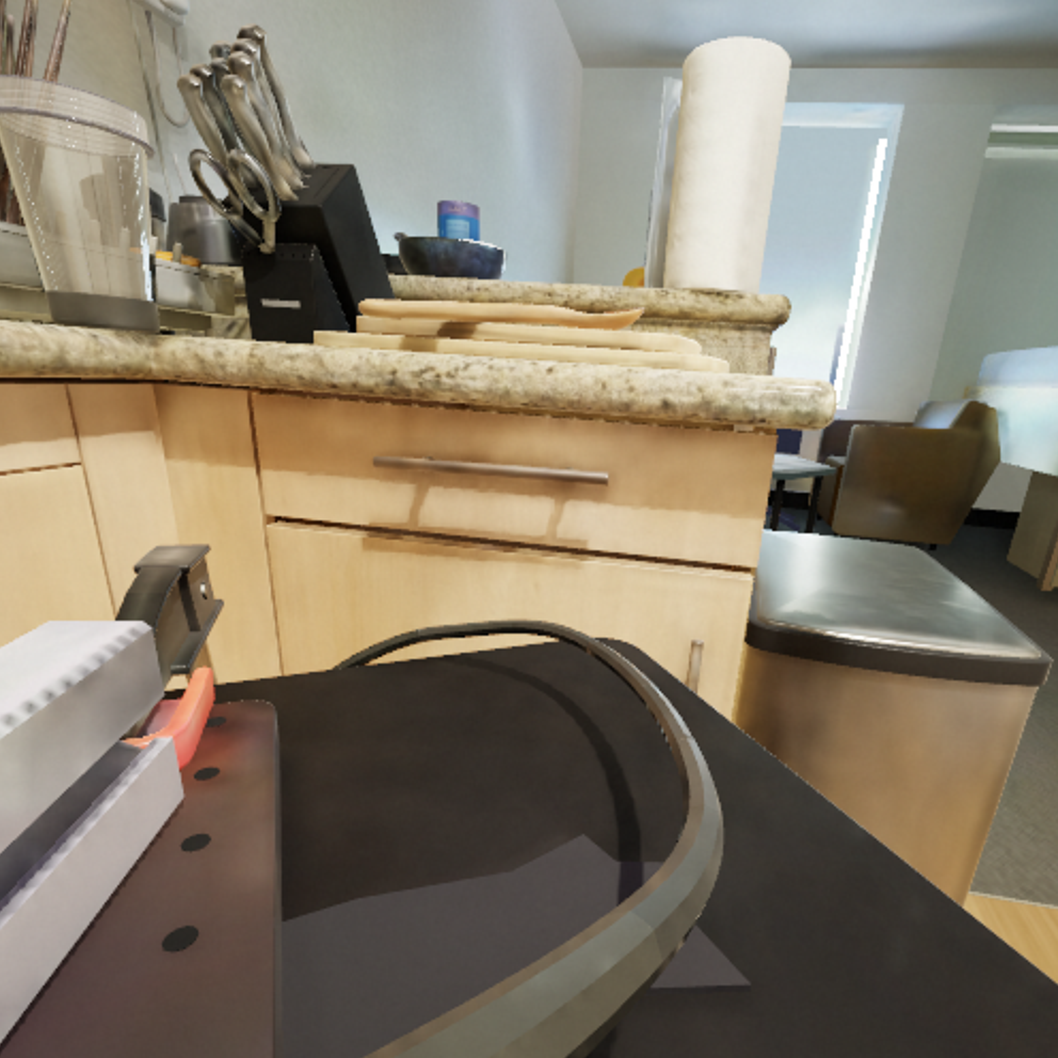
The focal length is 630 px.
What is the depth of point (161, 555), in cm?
20.5
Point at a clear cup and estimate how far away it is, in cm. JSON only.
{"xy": [45, 139], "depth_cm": 45.3}
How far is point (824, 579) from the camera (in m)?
0.695
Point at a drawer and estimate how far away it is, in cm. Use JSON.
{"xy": [589, 487], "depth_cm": 54.1}
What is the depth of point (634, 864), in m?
0.145
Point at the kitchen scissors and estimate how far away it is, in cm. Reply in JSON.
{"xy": [269, 229], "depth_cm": 73.1}
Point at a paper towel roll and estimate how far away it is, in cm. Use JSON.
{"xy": [736, 124], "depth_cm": 79.7}
